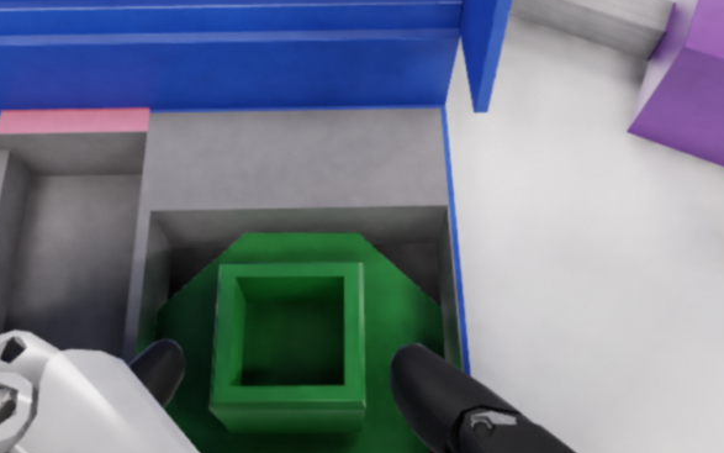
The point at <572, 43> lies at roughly 9.9 inches from the camera.
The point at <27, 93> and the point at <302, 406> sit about 4.3 inches from each other.
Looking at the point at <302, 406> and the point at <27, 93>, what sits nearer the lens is the point at <302, 406>.
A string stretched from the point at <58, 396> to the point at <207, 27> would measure 4.6 inches.
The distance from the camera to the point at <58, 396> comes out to 2.5 inches.
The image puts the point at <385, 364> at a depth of 6.7 inches.
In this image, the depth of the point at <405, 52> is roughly 6.6 inches.
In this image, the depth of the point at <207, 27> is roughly 6.4 inches.
